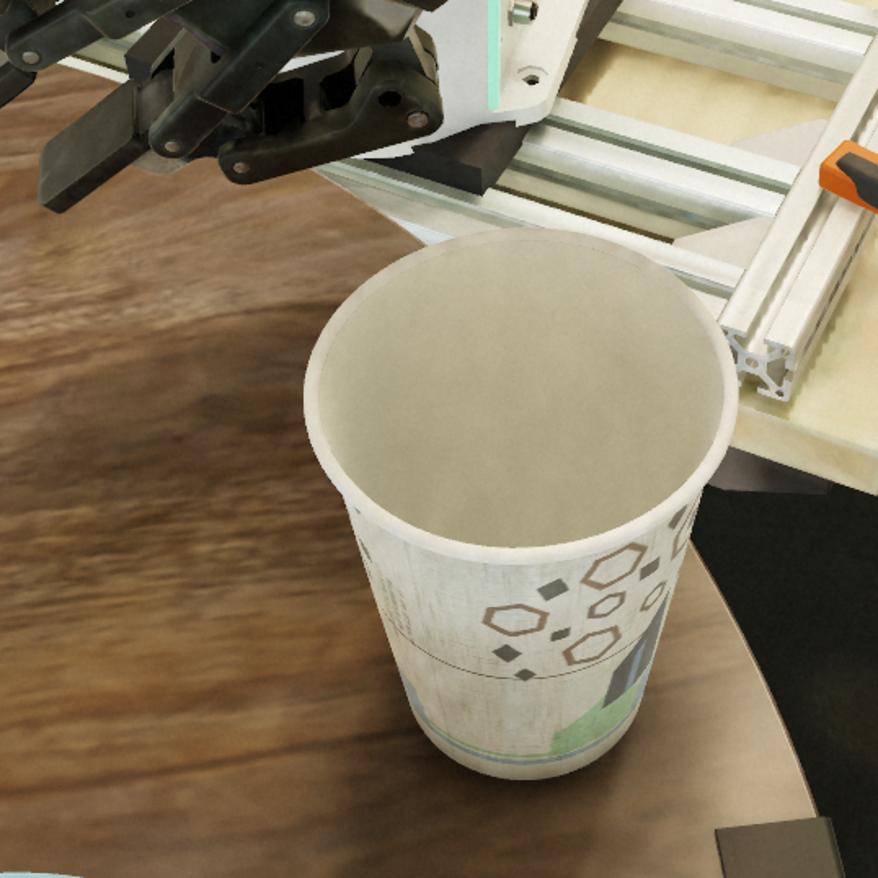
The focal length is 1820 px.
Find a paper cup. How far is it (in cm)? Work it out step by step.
Location: (498, 420)
Endpoints: (460, 236), (638, 706)
Size in the image = sqrt((638 - 460)^2 + (706 - 236)^2) = 503 px
Physical size: about 11.8 cm
Depth = focal length * physical size / size in the image = 1820 * 11.8 / 503 = 42.7 cm
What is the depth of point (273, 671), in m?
0.463
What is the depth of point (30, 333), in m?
0.544
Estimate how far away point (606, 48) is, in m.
0.997
